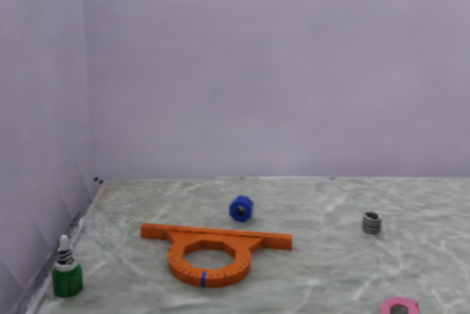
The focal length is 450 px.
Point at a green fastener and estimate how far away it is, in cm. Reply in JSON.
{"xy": [70, 272], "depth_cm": 46.4}
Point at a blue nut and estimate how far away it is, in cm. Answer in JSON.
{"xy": [246, 206], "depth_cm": 61.9}
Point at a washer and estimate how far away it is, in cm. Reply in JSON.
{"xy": [387, 308], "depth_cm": 42.8}
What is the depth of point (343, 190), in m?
0.733
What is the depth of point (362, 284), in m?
0.479
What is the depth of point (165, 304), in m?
0.451
